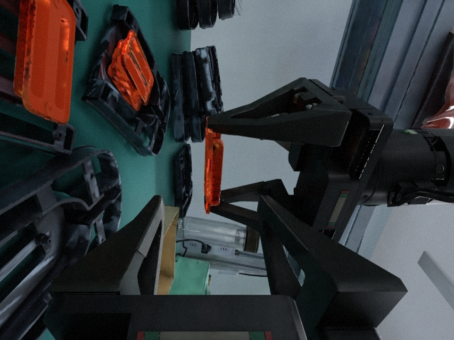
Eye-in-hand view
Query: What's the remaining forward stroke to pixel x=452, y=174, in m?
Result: 0.021 metres.
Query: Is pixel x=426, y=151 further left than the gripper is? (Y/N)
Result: N.
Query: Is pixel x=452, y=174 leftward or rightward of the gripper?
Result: Right.
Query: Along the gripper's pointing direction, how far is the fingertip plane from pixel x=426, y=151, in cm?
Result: 3.0 centimetres.
